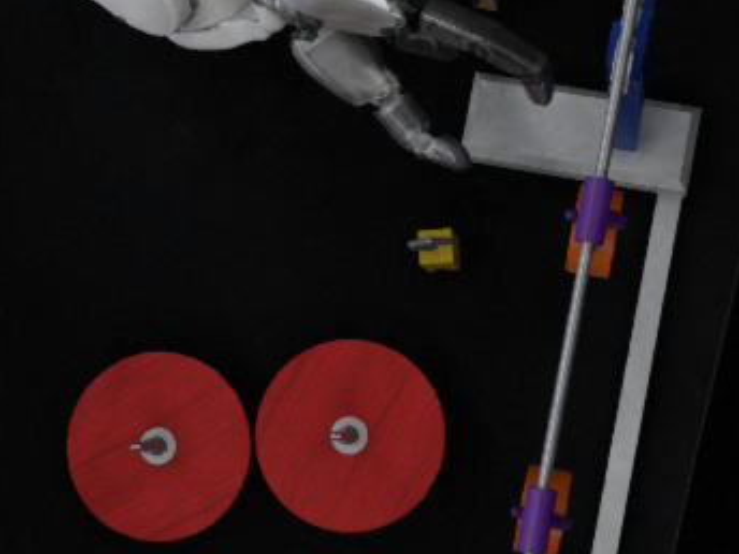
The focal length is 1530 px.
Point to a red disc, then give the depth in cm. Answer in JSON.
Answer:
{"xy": [329, 473], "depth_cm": 98.3}

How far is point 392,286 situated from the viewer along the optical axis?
1038 mm

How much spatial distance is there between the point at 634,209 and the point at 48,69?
0.423 metres

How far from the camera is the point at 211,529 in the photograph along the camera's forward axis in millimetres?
1041

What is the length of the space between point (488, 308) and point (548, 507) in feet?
1.130

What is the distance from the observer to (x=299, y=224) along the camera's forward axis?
1052 millimetres

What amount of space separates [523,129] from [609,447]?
0.217 m

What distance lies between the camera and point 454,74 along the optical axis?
1.045 meters

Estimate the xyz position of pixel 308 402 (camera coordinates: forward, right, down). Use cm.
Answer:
(99.0, -3.9, 8.1)

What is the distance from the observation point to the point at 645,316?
0.998 metres

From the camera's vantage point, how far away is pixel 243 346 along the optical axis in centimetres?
105.0

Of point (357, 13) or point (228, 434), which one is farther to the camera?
point (228, 434)

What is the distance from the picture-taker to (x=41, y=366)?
1.072 meters

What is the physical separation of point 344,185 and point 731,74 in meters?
0.269

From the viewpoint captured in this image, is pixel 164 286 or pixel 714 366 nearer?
pixel 714 366

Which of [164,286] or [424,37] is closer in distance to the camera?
[424,37]

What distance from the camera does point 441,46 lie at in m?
0.860

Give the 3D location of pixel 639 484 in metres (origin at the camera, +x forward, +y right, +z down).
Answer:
(0.999, 0.177, 0.136)
